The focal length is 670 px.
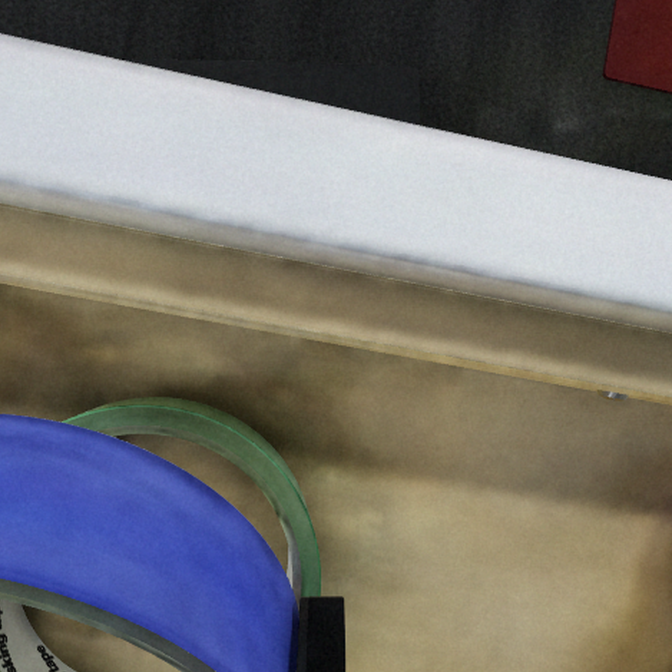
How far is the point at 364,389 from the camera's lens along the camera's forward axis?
0.650 ft

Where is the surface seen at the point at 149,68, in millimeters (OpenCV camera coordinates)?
(-25, -37, 91)

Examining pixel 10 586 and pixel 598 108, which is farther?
pixel 598 108

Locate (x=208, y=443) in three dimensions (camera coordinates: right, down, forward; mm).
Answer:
(-32, 27, 168)

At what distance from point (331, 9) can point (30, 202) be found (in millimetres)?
932

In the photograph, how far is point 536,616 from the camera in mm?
204

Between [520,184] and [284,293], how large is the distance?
0.141 feet

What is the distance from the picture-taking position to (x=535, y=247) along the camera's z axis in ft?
0.315

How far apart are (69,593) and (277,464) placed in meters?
0.103

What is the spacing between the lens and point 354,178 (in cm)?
9.3

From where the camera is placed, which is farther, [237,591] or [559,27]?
[559,27]

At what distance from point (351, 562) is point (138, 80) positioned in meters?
0.151

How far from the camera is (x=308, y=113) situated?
0.093 m

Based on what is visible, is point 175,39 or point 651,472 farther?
point 175,39

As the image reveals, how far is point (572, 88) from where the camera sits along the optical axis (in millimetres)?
967

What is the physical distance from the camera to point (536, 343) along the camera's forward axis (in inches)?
4.73

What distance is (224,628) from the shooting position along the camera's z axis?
0.259 feet

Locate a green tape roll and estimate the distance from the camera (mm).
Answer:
[305,569], 170 mm
